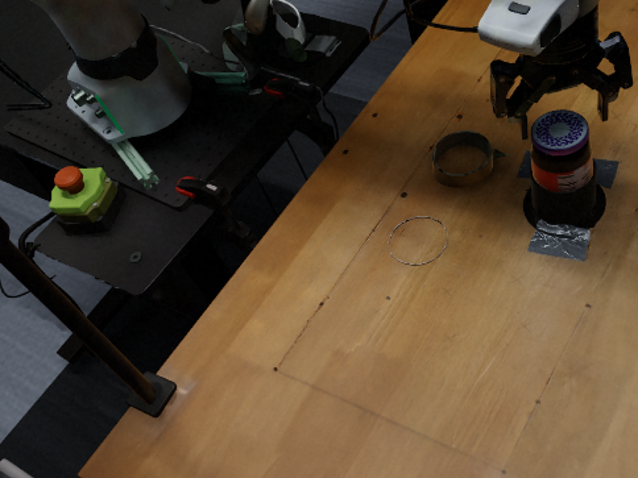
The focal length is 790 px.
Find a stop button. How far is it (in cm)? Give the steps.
Location: (90, 211)
Edge pixels: (86, 234), (89, 168)
Apparent size = √((89 - 86)² + (234 - 168)²) = 66 px
True size ≈ 9.9 cm
Depth = focal length × true size / apparent size = 790 × 9.9 / 66 = 118.5 cm
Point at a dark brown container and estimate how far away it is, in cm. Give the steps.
Location: (562, 166)
Edge pixels: (532, 169), (592, 163)
Apparent size = √((592 - 532)² + (169 - 163)²) = 60 px
True size ≈ 7.0 cm
Depth = focal length × true size / apparent size = 790 × 7.0 / 60 = 92.2 cm
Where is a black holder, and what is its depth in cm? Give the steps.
Location: (558, 236)
Edge pixels: (524, 198), (604, 212)
Apparent size = √((604 - 524)² + (212 - 198)²) = 81 px
True size ≈ 10.3 cm
Depth = focal length × true size / apparent size = 790 × 10.3 / 81 = 100.5 cm
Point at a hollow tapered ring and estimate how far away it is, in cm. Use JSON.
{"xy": [298, 34], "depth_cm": 133.8}
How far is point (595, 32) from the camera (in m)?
0.779
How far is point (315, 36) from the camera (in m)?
1.343
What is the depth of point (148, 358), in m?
2.103
